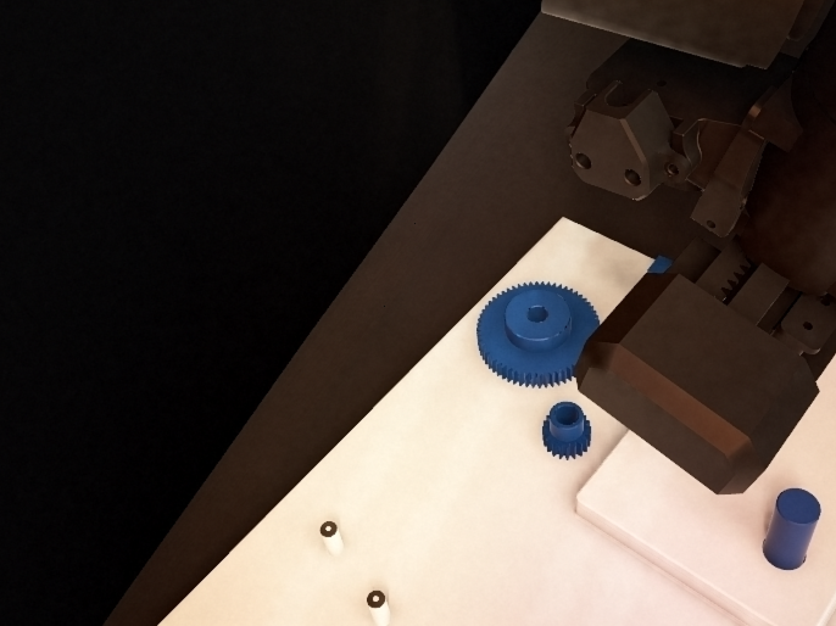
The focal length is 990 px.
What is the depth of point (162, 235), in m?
0.986
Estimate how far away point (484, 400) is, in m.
0.487
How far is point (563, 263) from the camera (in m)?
0.541
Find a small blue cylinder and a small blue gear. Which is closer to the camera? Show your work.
Small blue cylinder: at (792, 531), depth ≈ 37.5 cm
Small blue gear: at (561, 435), depth ≈ 45.0 cm
Compare the depths: 37.5 < 45.0
Closer: small blue cylinder
